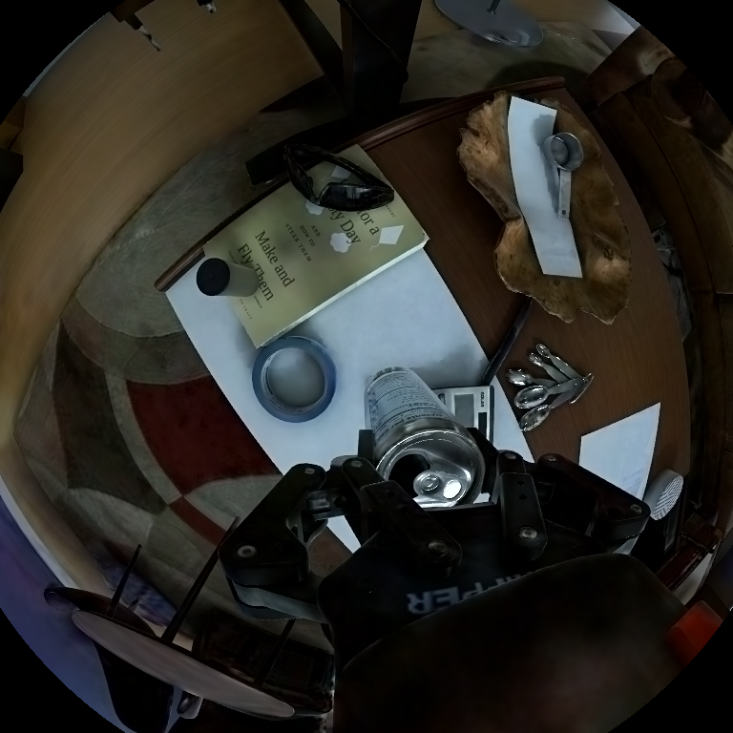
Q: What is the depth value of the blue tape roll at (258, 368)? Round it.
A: 32cm.
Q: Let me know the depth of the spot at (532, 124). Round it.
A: 26cm.
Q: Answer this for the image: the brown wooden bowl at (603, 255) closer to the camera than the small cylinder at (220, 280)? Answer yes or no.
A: No.
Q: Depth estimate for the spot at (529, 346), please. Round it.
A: 34cm.
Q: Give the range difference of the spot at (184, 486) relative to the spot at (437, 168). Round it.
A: 51cm.
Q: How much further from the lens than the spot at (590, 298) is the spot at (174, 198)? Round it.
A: 36cm.
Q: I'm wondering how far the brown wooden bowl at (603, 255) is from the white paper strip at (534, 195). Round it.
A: 12cm.
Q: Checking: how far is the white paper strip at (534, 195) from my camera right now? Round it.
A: 30cm.
